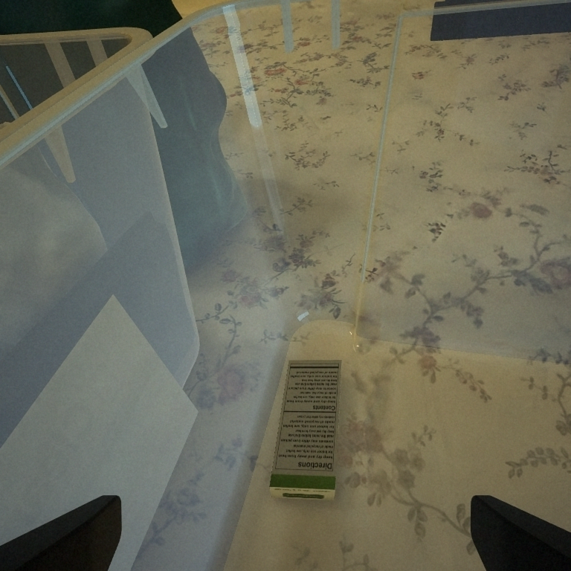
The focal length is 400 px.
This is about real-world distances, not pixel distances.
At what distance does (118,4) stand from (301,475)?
1.161ft

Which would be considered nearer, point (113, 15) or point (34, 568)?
point (34, 568)

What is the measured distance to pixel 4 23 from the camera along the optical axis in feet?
0.909

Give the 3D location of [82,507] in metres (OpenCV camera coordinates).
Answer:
(-0.043, 0.047, 0.086)

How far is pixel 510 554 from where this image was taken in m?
0.078

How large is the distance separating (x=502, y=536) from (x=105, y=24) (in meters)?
0.351

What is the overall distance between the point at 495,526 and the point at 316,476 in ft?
0.690

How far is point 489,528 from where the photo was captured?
0.085 meters

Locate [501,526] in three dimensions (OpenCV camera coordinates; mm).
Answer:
(44, 49, 81)

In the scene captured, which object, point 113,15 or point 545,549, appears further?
point 113,15

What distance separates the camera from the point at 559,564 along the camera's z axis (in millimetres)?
66

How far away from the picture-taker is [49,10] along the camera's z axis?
0.270 m

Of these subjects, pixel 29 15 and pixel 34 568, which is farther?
pixel 29 15

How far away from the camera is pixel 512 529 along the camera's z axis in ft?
0.254

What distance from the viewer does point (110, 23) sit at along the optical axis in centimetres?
28.2

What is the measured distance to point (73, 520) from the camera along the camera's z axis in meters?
0.079

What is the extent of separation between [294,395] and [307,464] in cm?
5.4
